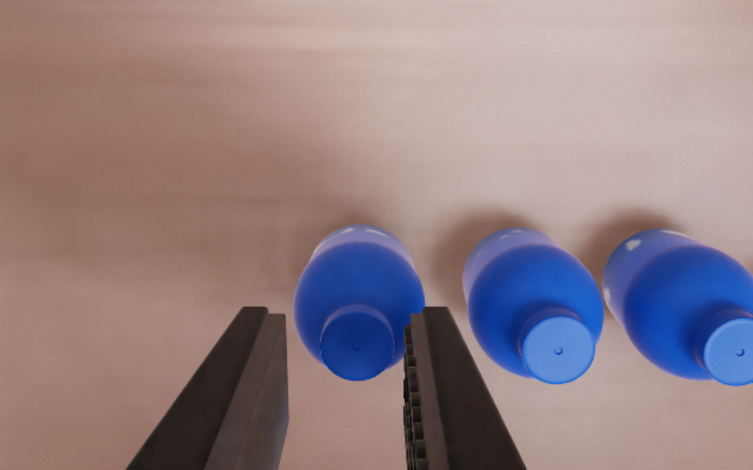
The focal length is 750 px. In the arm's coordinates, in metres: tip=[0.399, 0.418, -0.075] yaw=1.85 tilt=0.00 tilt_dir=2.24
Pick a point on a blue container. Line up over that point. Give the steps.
Blue container: pixel (650, 272)
Going straight down, the gripper lands at: (345, 364)
Offset right in the picture ≈ 0.057 m
Offset up in the picture ≈ 0.011 m
Picture right, in the arm's axes = (cos(yaw), sin(yaw)) = (cos(1.85), sin(1.85)) = (-0.276, 0.961)
Picture up, in the arm's axes = (-sin(yaw), cos(yaw)) = (-0.961, -0.276)
Move = offset right × picture right + offset up × picture up = 0.057 × (-0.276, 0.961) + 0.011 × (-0.961, -0.276) = (-0.026, 0.052) m
New position = tip + move = (0.399, 0.418) + (-0.026, 0.052) = (0.373, 0.470) m
Distance to move = √((-0.026)² + 0.052²) = 0.058 m
Already lined up (within 0.02 m)? 0.058 ≥ 0.02, so no
